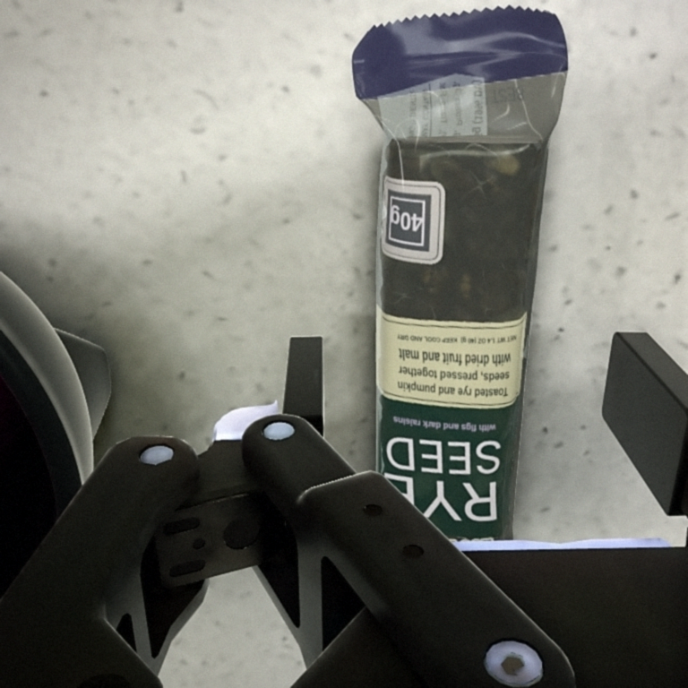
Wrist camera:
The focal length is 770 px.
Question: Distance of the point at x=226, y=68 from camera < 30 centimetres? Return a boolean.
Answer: true

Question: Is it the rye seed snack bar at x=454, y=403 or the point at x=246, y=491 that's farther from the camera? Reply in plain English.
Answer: Measured from the camera, the farther of the rye seed snack bar at x=454, y=403 and the point at x=246, y=491 is the rye seed snack bar at x=454, y=403.

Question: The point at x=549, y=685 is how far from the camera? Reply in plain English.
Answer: The point at x=549, y=685 lies at roughly 7.1 centimetres from the camera.

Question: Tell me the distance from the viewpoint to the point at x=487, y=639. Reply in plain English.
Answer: Seen from the camera, the point at x=487, y=639 lies at a depth of 7.5 centimetres.

